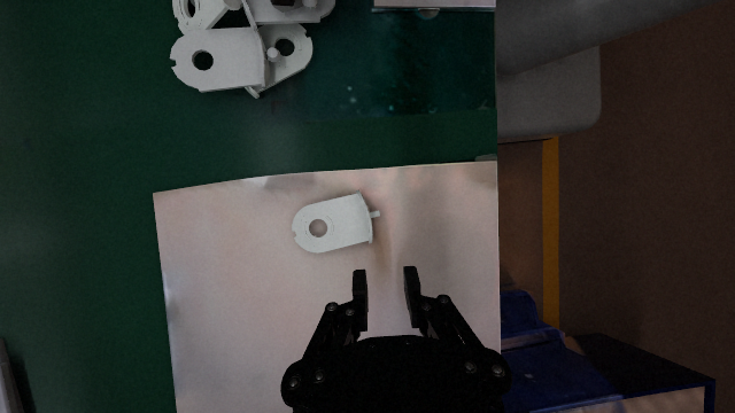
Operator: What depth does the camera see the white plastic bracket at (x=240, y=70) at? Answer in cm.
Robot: I'd say 27.2 centimeters.
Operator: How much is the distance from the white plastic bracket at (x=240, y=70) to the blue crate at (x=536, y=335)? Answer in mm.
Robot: It comes to 1255 millimeters.
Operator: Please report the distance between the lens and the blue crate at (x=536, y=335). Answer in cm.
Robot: The camera is 106.4 centimeters from the blue crate at (x=536, y=335).
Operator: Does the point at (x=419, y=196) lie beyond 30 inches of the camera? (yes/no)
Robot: no
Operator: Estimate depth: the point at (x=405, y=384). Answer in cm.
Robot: Approximately 10.8 centimeters.
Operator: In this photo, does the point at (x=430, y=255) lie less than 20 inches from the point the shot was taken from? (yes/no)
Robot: yes
